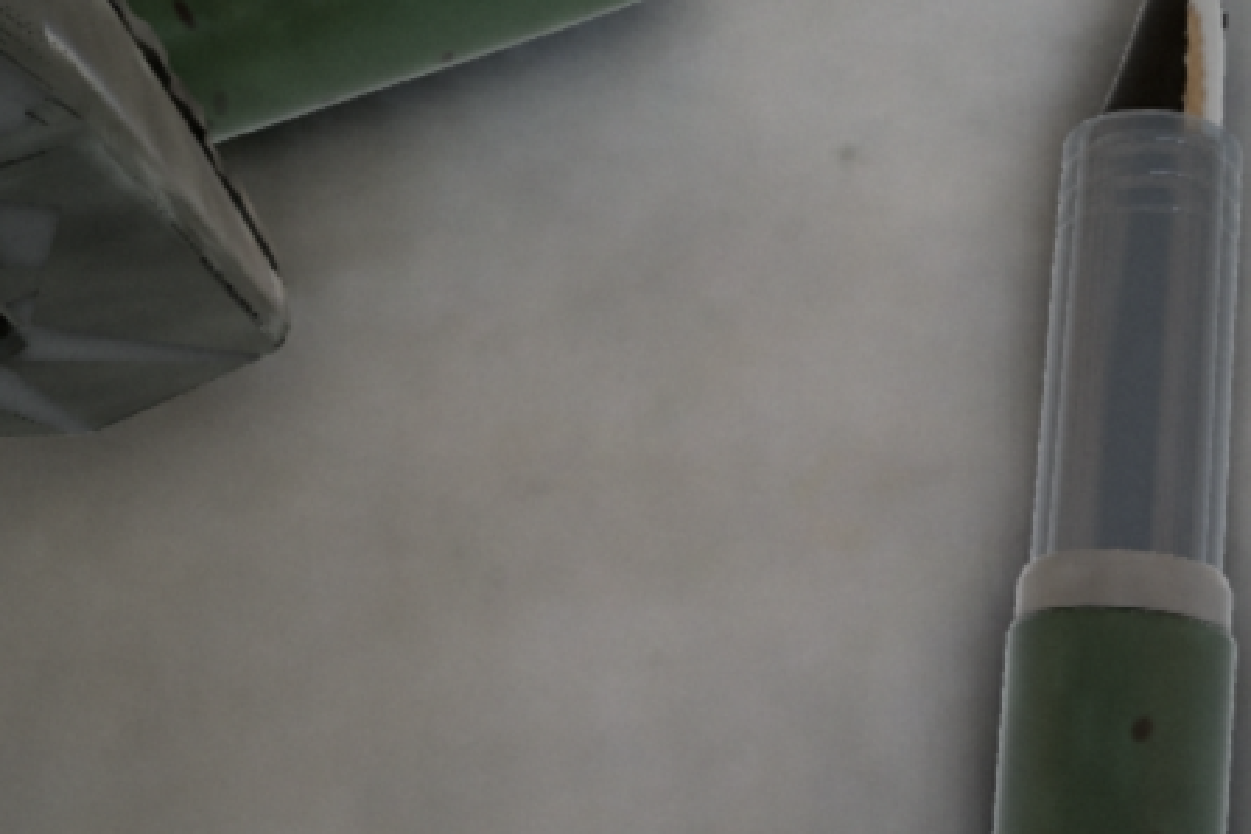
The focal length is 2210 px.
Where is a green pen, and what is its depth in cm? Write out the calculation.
Location: (1143, 281)
Opposite edges: (1024, 567), (1225, 579)
Size in the image = √((1225 - 1024)² + (579 - 567)²) = 201 px
True size ≈ 1.1 cm
Distance from the camera = focal length × true size / size in the image = 2210 × 1.1 / 201 = 12.1 cm
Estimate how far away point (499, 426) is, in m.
0.135
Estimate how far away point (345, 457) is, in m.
0.136
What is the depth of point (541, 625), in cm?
13.1
